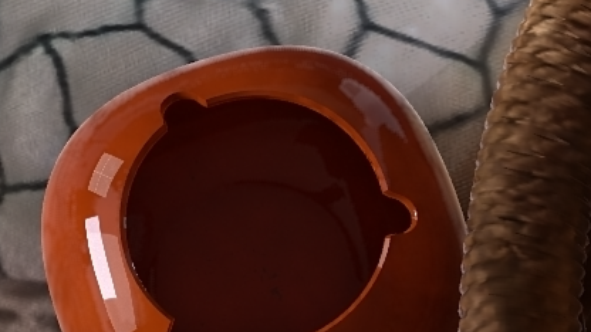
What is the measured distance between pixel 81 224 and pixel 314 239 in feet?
0.222

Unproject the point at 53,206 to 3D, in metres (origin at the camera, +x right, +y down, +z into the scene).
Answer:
(-0.053, 0.009, 1.033)

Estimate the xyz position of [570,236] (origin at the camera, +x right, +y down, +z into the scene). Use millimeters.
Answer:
(58, 15, 1002)

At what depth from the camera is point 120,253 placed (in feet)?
3.331

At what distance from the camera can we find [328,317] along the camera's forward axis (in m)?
1.062

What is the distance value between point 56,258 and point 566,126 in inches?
4.54

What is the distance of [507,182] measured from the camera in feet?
3.289

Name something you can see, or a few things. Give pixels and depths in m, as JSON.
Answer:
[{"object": "orange pot", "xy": [317, 260], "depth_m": 1.066}]

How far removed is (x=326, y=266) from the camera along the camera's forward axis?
1.066m

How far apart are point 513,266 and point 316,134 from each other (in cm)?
8.8

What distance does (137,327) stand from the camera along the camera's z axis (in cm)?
101.2

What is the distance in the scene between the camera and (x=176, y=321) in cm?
106.2

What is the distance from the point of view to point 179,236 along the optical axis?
3.503 feet

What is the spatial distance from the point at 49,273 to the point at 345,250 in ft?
0.236

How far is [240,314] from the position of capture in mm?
1063
